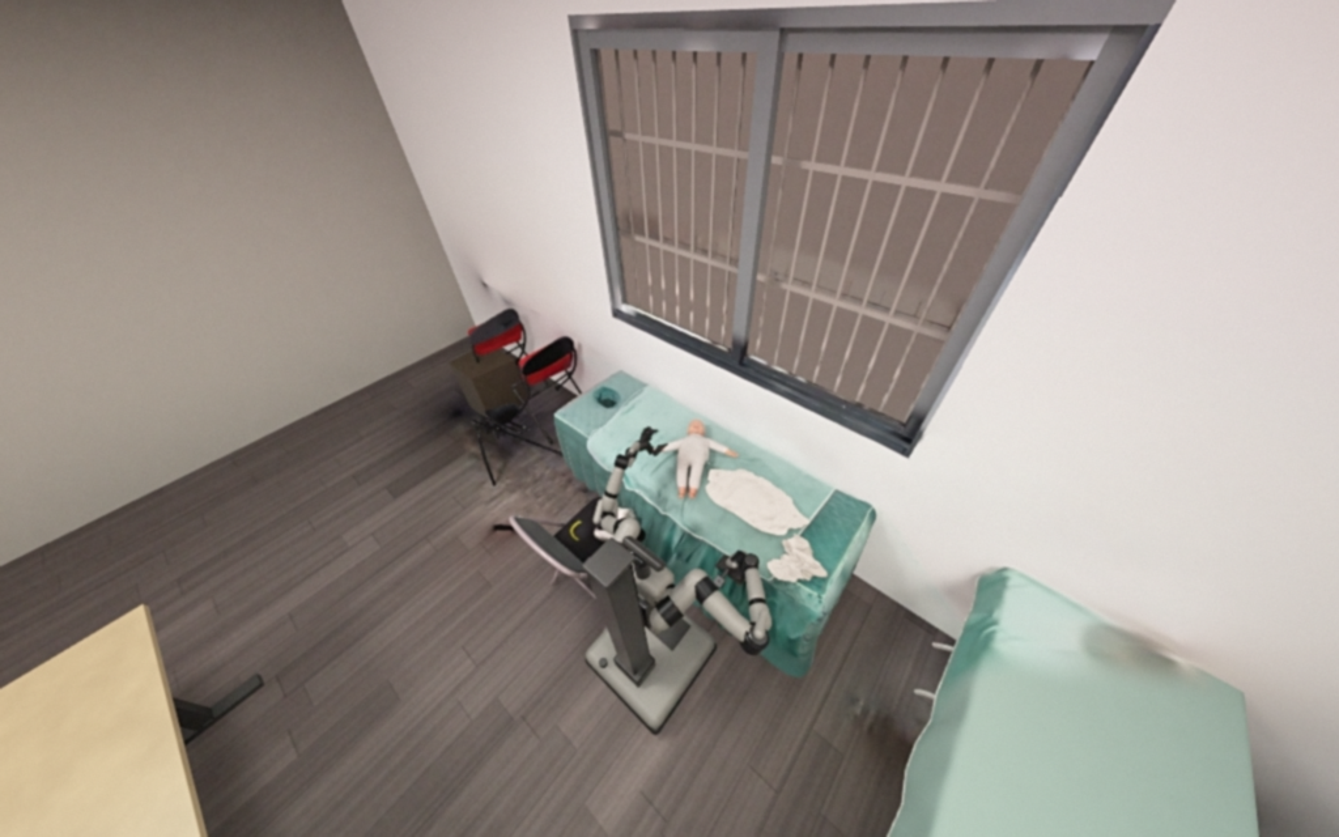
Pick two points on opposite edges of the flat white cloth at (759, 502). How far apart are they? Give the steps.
Physical span ≈ 50.9 cm
Opposite edges: (710, 472), (798, 527)
Apparent span = √((798 - 710)² + (527 - 472)²) = 104 px
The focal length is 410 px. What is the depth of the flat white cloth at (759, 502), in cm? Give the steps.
Distance from the camera = focal length × physical span / apparent span = 410 × 50.9 / 104 = 200.7 cm
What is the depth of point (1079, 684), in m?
1.429
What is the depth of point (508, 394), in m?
3.419
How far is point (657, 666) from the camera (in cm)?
196.9
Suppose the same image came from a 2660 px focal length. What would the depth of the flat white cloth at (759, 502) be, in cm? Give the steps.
Distance from the camera = focal length × physical span / apparent span = 2660 × 50.9 / 104 = 1301.9 cm
